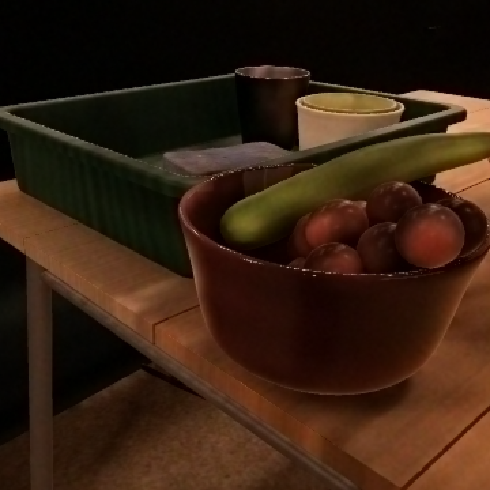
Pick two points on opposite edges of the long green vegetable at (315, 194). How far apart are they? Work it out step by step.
Actual span ≈ 14.3 cm
Edge pixels: (220, 232), (479, 132)
Span in the image = √((479 - 220)² + (232 - 132)²) = 278 px
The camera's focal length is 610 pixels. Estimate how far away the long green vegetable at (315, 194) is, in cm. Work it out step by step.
Distance = focal length · actual span / span in the image = 610 · 14.3 / 278 = 31.4 cm
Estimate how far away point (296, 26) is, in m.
1.092
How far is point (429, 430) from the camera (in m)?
0.263
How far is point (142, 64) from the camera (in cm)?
87.2
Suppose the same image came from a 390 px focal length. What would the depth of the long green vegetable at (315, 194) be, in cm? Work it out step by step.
Distance = focal length · actual span / span in the image = 390 · 14.3 / 278 = 20.1 cm
